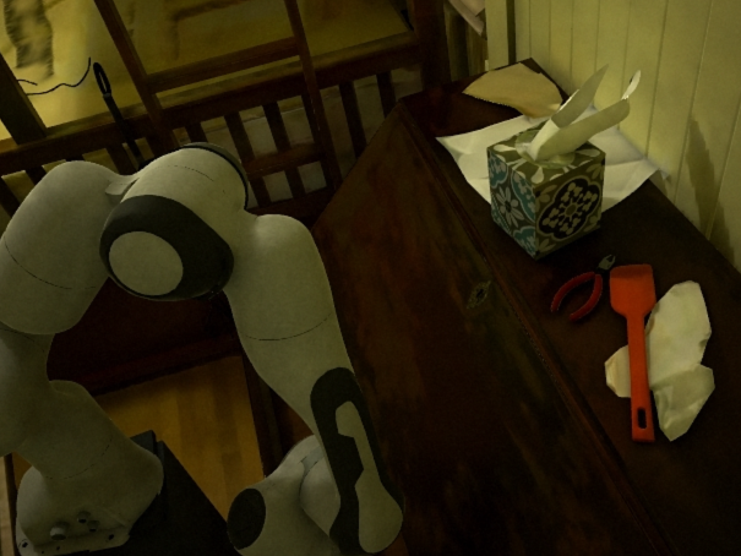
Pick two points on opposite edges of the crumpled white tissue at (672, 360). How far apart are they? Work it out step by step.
Real span ≈ 6.3 cm
Edge pixels: (646, 362), (701, 359)
Span in pixels = √((701 − 646)² + (362 − 359)²) = 55 px
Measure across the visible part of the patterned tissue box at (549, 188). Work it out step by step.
Real span ≈ 16.7 cm
Edge pixels: (521, 131), (575, 239)
Span in pixels = √((575 − 521)² + (239 − 131)²) = 121 px
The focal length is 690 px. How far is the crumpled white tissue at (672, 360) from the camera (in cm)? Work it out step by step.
Depth = focal length × real span / span in pixels = 690 × 6.3 / 55 = 79.0 cm
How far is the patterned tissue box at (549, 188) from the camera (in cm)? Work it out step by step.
Depth = focal length × real span / span in pixels = 690 × 16.7 / 121 = 95.2 cm
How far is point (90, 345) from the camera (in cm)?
215.9
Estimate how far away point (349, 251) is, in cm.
126.6
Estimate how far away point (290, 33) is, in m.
2.045
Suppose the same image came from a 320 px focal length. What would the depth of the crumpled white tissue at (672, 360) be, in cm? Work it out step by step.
Depth = focal length × real span / span in pixels = 320 × 6.3 / 55 = 36.7 cm
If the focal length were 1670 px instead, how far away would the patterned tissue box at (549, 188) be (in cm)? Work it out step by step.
Depth = focal length × real span / span in pixels = 1670 × 16.7 / 121 = 230.5 cm
